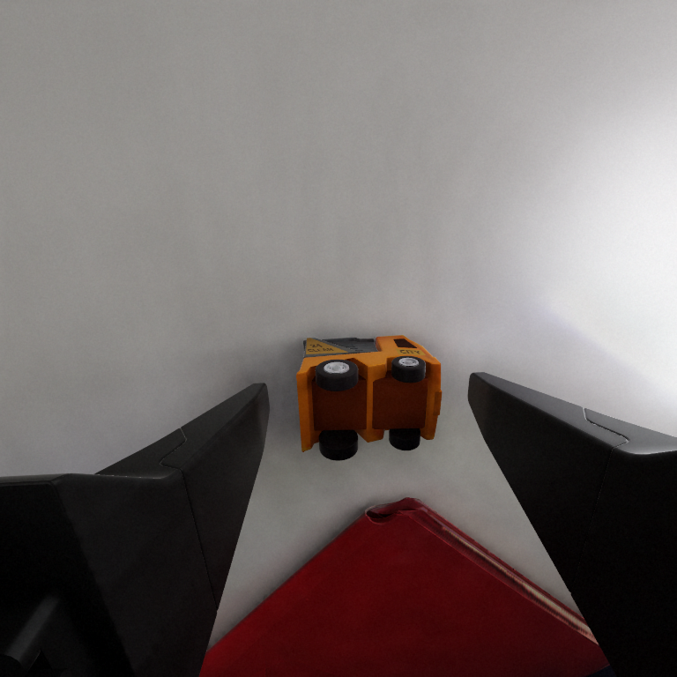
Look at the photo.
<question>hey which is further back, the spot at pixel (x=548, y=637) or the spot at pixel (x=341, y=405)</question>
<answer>spot at pixel (x=548, y=637)</answer>
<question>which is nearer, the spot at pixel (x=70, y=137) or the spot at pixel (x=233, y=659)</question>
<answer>spot at pixel (x=70, y=137)</answer>
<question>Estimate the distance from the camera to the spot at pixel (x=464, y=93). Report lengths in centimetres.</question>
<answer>9.8</answer>
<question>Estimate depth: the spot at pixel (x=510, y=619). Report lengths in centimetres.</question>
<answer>16.2</answer>
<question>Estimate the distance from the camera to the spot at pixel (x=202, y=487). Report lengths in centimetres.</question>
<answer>6.6</answer>
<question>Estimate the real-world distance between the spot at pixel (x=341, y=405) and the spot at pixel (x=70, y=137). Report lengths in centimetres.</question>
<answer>11.3</answer>
